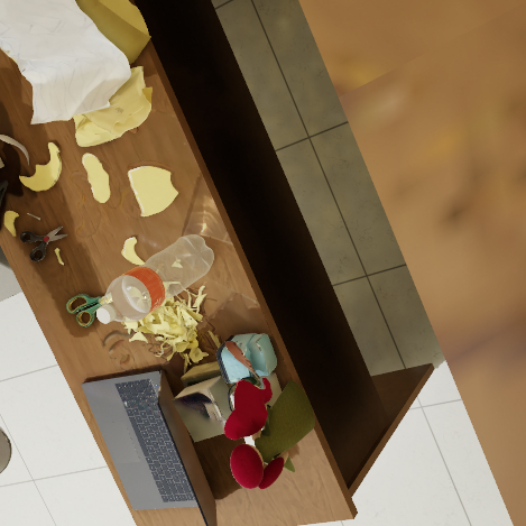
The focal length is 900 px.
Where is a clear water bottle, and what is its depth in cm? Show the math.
Position in the image: (163, 268)
Opposite edges: (145, 261), (170, 297)
Size in pixels = sqrt((170 - 145)^2 + (297 - 261)^2) = 44 px
Physical size: about 8.0 cm
Distance from the camera = focal length * physical size / size in pixels = 900 * 8.0 / 44 = 163.6 cm
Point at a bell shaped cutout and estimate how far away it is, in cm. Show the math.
Position in the image: (142, 182)
Opposite edges: (146, 166), (162, 210)
Size in pixels = sqrt((162 - 146)^2 + (210 - 166)^2) = 47 px
Physical size: about 9.4 cm
Distance from the camera = focal length * physical size / size in pixels = 900 * 9.4 / 47 = 180.0 cm
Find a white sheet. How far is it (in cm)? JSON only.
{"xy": [67, 81], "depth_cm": 171.6}
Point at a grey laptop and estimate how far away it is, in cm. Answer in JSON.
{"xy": [145, 418], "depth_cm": 200.4}
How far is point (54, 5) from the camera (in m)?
1.541
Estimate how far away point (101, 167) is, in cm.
183.2
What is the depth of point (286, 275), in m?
1.945
